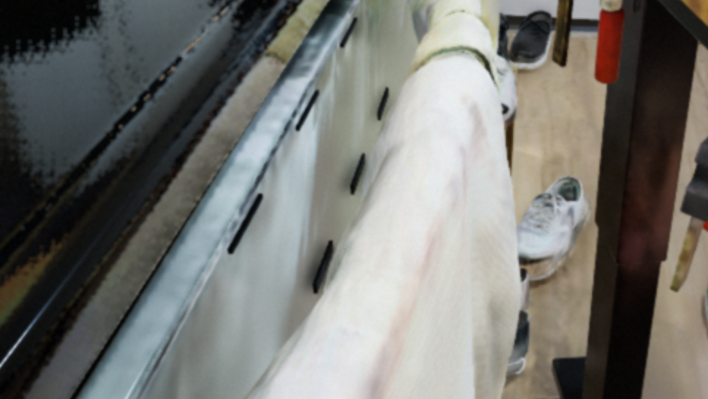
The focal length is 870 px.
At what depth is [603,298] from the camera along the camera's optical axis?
105.5 cm

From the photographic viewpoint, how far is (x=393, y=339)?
289 millimetres

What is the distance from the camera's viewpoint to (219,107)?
0.288 m

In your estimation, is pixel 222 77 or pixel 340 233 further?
pixel 340 233

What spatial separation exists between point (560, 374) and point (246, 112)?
1100 millimetres

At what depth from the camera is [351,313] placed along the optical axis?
0.288m

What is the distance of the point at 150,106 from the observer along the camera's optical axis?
277 mm

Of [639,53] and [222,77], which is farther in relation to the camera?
[639,53]

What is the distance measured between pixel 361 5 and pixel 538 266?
119.8cm

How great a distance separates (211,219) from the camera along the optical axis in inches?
11.60

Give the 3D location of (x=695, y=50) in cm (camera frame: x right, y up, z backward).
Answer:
(32.9, 14.3, -84.1)

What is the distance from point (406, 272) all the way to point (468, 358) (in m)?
0.121

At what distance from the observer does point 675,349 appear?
4.786 feet

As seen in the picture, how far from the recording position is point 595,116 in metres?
2.149

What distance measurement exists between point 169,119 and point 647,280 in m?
0.832

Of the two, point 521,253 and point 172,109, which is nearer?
point 172,109

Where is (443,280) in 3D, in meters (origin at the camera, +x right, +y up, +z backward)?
(0.035, -0.032, -0.346)
